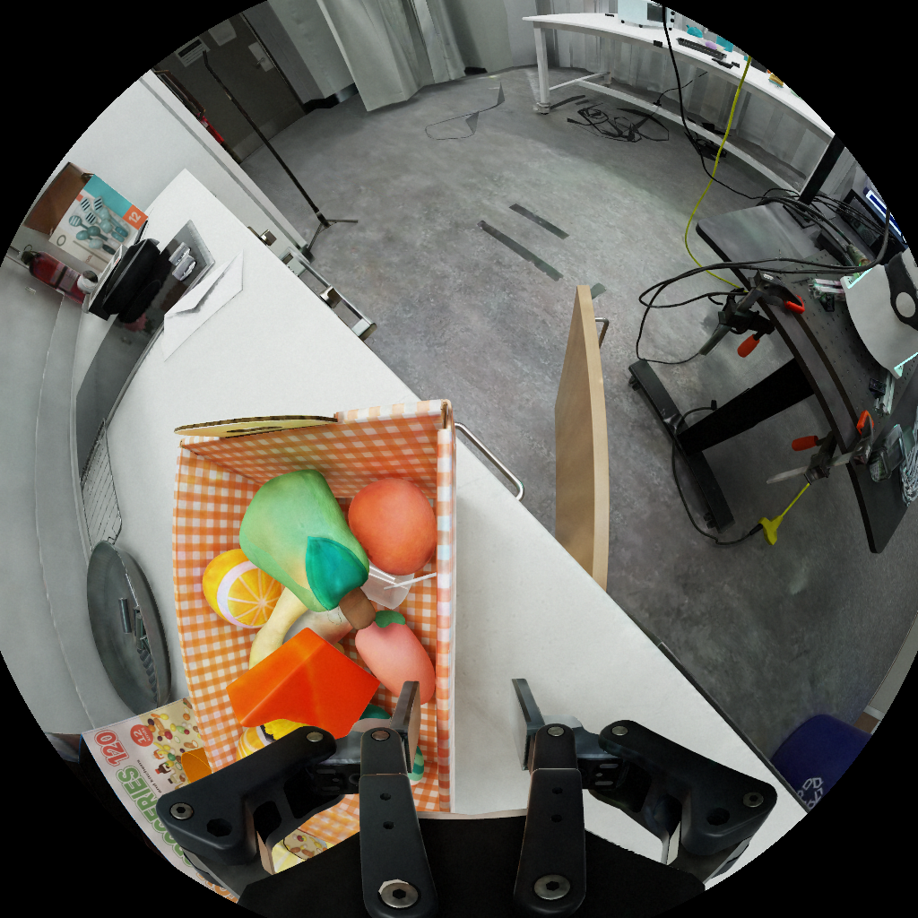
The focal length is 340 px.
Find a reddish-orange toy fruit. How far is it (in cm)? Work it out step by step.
Pixel: (386, 505)
Edges: (369, 484), (422, 567)
Apparent size = √((422 − 369)² + (567 − 484)²) = 98 px
Real size ≈ 5.4 cm
Depth = focal length × real size ÷ apparent size = 340 × 5.4 ÷ 98 = 18.7 cm
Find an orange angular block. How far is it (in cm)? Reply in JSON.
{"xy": [304, 679], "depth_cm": 14.0}
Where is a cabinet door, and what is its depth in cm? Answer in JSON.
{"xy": [583, 454], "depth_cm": 47.5}
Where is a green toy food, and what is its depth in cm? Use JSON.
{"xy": [301, 516], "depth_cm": 15.2}
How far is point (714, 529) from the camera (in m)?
0.91
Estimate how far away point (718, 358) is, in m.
1.00
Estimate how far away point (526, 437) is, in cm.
109.7
